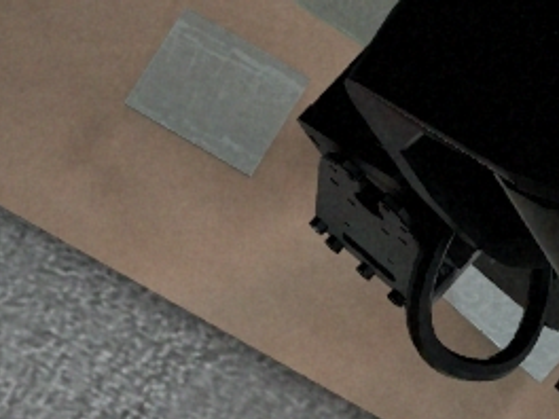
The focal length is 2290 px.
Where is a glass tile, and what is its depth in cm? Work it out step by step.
Pixel: (210, 100)
Edges: (154, 55), (281, 129)
Size in pixels = √((281 - 154)² + (129 - 55)²) = 147 px
Actual size ≈ 5.5 cm
Depth = focal length × actual size / size in pixels = 2290 × 5.5 / 147 = 85.7 cm
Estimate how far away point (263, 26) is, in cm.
86.9
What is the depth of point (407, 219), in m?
0.578
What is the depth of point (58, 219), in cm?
85.0
